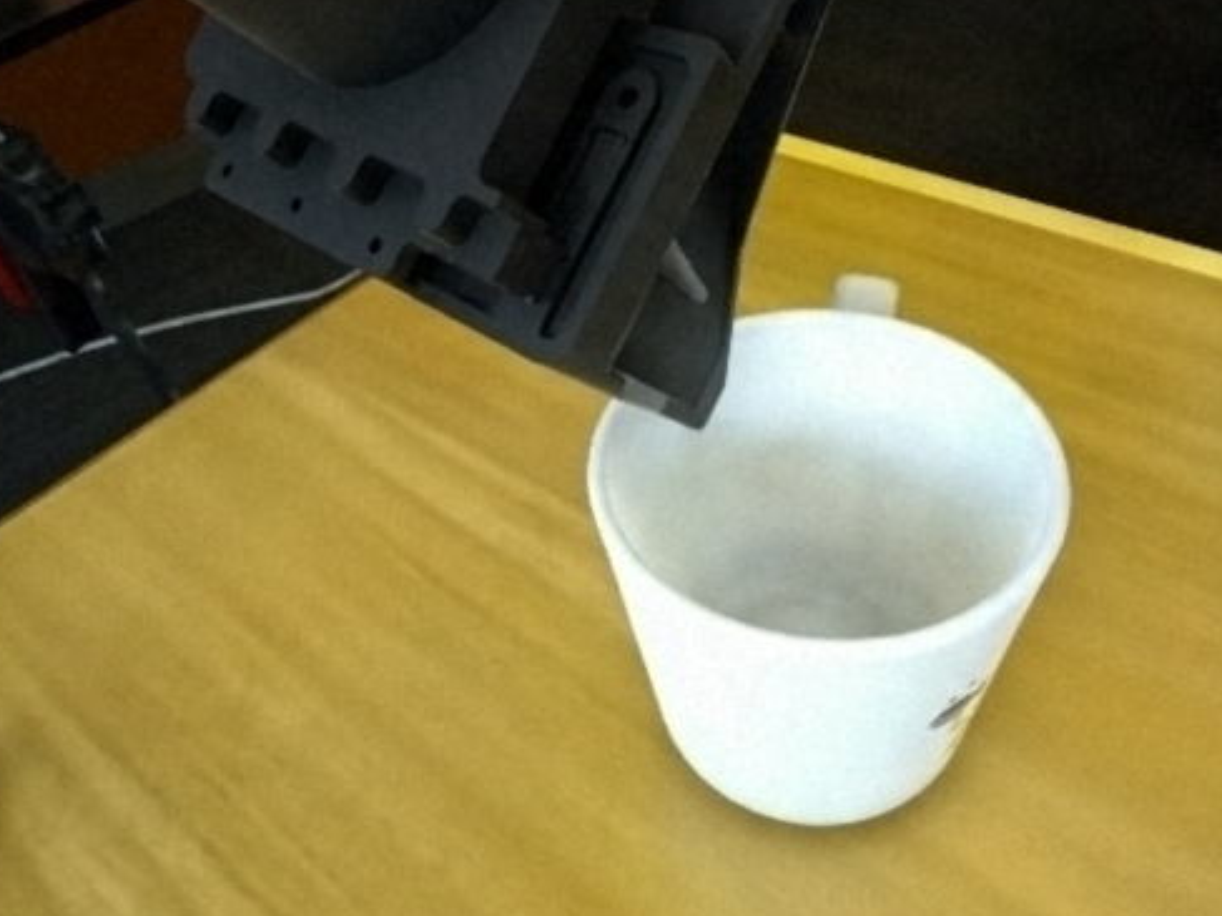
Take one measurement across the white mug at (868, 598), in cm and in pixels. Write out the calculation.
Physical size ~ 10.9 cm
Endpoints: (750, 316), (940, 770)
Size in pixels = sqrt((940 - 750)**2 + (770 - 316)**2) = 492 px
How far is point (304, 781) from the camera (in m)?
0.26
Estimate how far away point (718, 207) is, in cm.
18.3
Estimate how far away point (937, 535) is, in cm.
25.1
